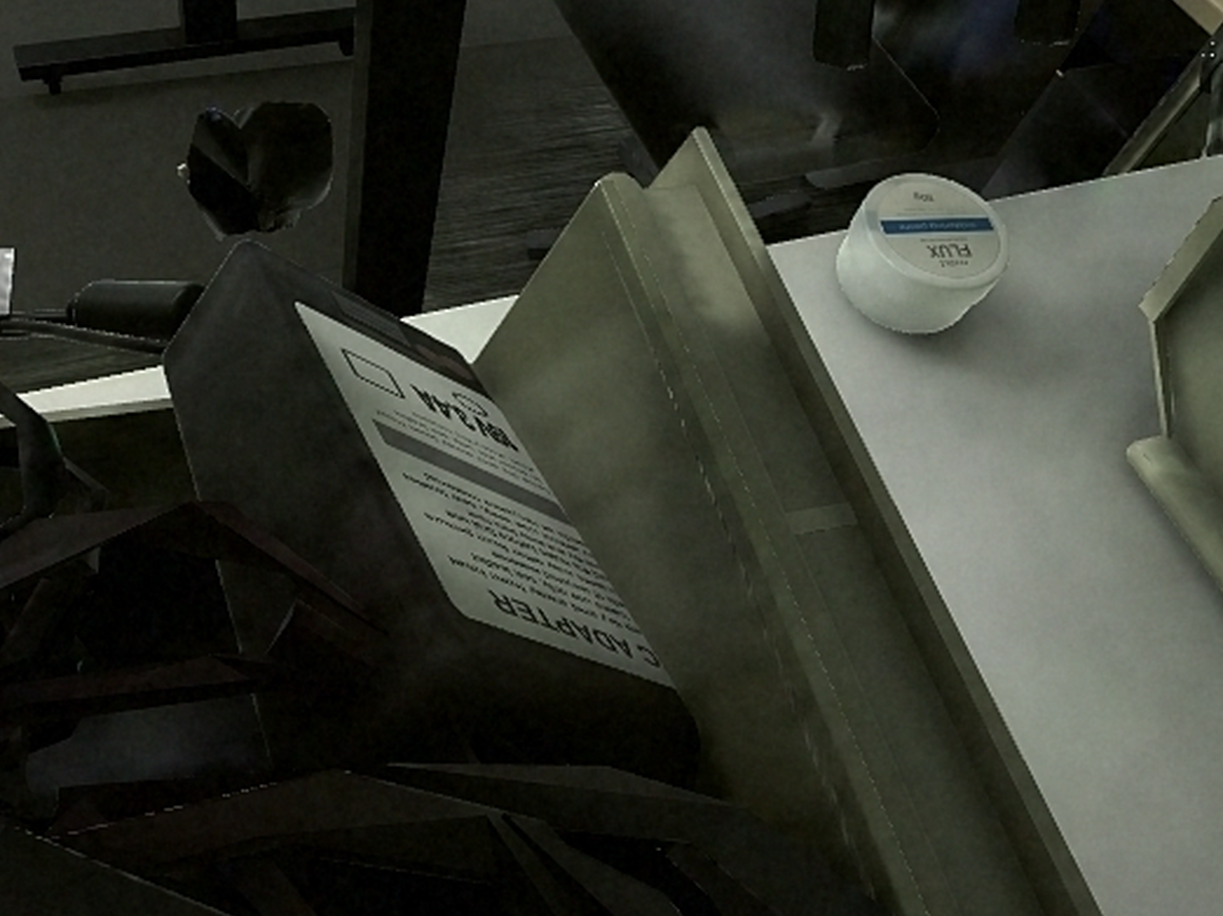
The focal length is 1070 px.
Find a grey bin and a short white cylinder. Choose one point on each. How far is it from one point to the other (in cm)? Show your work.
Grey bin: pixel (849, 696), depth ≈ 11.4 cm
Short white cylinder: pixel (898, 279), depth ≈ 37.1 cm
Gap across the image ≈ 11.7 cm
Depth gap = 37.1 - 11.4 = 25.7 cm
Distance = √(gap across the image² + depth gap²) = √(11.7² + 25.7²) = 28.2 cm
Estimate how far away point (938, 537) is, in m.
0.343
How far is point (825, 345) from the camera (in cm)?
38.3
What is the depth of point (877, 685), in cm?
11.7
